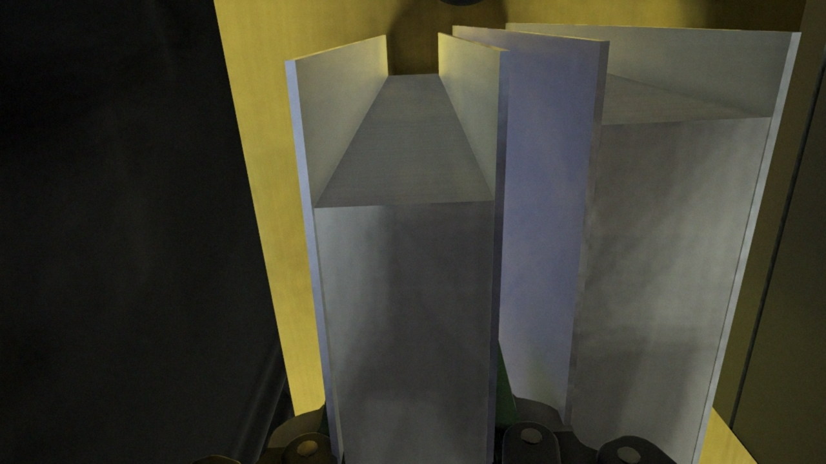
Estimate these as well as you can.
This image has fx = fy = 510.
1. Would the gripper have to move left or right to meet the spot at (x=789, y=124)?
right
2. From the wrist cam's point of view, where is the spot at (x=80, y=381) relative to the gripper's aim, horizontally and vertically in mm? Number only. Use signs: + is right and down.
-295, 202
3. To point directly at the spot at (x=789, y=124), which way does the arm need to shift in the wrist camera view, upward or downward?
up
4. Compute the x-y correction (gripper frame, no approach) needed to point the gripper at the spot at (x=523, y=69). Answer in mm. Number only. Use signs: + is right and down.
30, -86
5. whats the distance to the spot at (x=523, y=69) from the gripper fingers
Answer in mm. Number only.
92
